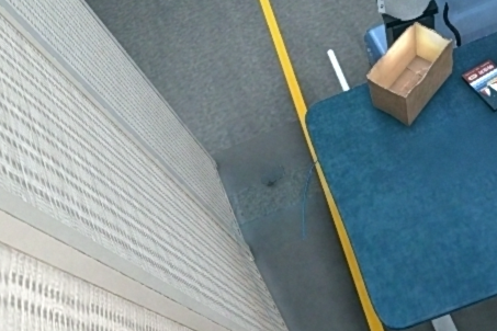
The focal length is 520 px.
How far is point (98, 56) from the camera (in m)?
1.452
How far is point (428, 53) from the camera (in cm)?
157.8
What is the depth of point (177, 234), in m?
1.252
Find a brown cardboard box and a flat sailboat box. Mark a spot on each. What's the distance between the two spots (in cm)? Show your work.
Brown cardboard box: at (429, 58), depth ≈ 159.6 cm
Flat sailboat box: at (487, 89), depth ≈ 149.1 cm
Difference across the image ≈ 16.9 cm
Depth difference = 159.6 − 149.1 = 10.5 cm
Total distance = √(difference across the image² + depth difference²) = √(16.9² + 10.5²) = 19.9 cm
